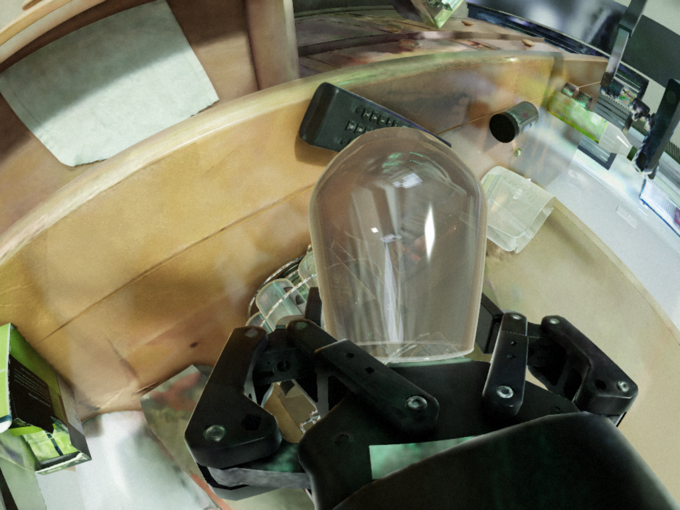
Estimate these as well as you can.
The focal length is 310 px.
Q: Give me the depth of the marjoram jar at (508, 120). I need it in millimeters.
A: 350 mm
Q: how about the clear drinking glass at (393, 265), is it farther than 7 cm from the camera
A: yes
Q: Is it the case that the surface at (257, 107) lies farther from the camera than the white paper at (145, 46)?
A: no
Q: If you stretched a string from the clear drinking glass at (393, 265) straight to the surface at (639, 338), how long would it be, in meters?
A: 0.811 m
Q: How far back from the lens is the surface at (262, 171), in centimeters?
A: 22.4 cm
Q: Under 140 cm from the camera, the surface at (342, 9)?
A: yes
